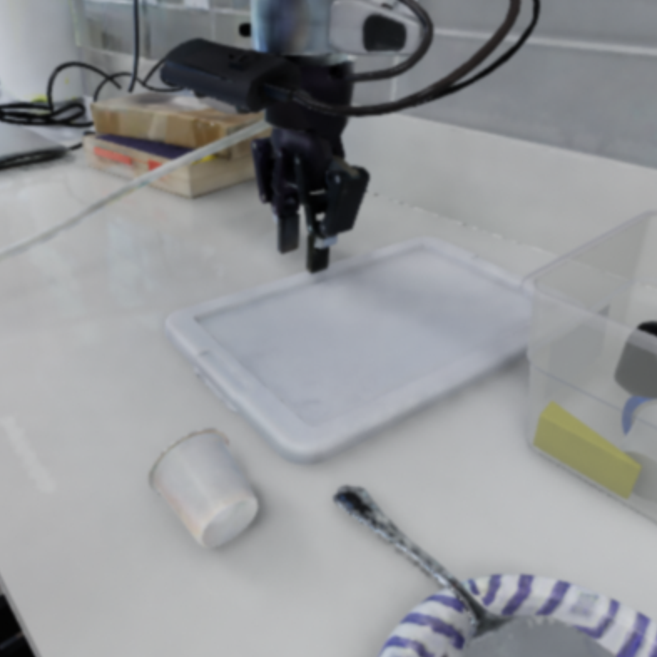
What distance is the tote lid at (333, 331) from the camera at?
18.6 in
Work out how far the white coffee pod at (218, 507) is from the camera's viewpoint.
10.9 in
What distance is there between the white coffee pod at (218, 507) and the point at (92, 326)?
10.3 in
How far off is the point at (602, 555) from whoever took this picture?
12.2 in
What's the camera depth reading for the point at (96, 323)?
18.8 in
